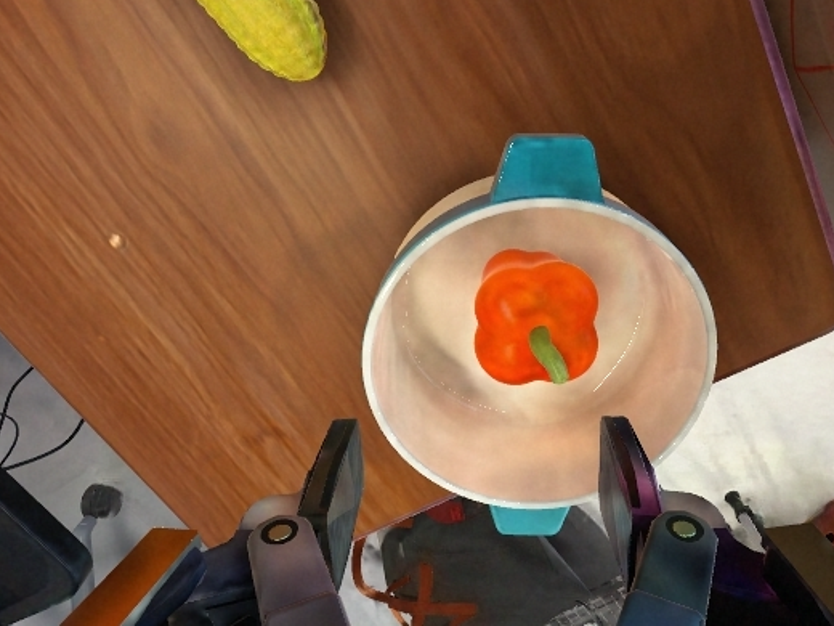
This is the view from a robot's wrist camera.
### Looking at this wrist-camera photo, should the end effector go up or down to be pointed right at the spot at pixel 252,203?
Should be up.

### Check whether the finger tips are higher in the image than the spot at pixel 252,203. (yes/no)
No.

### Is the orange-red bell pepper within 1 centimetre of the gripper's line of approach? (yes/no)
no

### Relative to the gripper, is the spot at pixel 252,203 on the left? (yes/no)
yes

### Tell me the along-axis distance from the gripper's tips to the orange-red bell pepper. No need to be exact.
Looks like 6 centimetres.

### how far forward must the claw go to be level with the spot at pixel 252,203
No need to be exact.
Still 11 centimetres.

